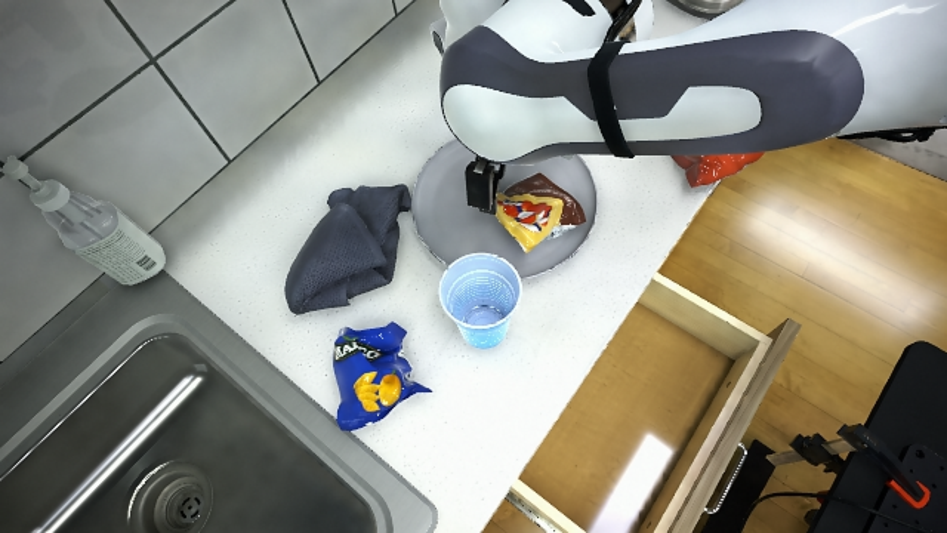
required jaw opening for the dark grey cloth at column 324, row 265 - 0.120 meters.
the clear pump bottle at column 127, row 245 size along longest axis - 0.150 meters.
grip width for the clear pump bottle at column 127, row 245 - 0.073 meters.
farther from viewpoint the snack bag at column 523, row 208 vs the blue chip bag at column 369, row 369 - The snack bag.
depth of the dark grey cloth at column 324, row 265 - 0.664 meters.
